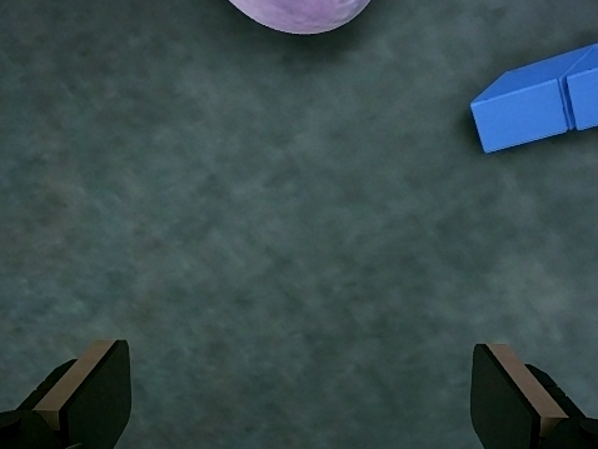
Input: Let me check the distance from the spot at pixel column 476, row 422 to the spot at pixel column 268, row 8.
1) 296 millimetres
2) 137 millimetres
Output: 2)
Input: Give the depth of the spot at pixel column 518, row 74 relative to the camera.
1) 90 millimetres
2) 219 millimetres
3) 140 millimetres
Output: 2)
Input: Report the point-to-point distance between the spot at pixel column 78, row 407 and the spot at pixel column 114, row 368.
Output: 21 millimetres.
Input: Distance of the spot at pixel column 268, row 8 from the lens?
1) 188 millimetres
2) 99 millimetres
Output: 1)
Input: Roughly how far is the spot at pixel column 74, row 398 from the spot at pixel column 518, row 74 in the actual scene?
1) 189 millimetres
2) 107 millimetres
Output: 1)
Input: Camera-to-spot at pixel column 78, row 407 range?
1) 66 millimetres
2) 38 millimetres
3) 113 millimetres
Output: 3)
